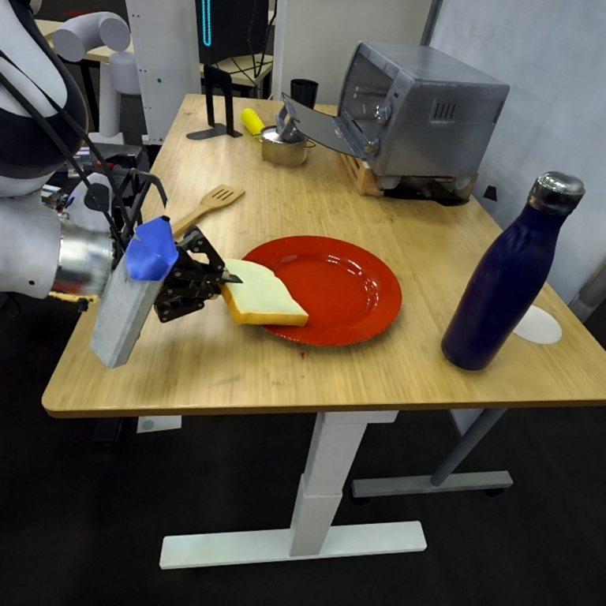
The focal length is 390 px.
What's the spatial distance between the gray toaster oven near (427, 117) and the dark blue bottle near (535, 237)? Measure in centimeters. 44.0
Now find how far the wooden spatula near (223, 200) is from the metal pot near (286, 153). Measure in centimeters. 24.1
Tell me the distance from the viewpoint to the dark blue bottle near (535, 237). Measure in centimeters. 39.3
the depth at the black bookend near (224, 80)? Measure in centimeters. 98.0
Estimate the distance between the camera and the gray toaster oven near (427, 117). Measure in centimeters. 73.0
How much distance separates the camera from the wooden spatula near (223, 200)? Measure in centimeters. 78.6
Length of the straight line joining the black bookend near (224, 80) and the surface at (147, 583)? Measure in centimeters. 128.4
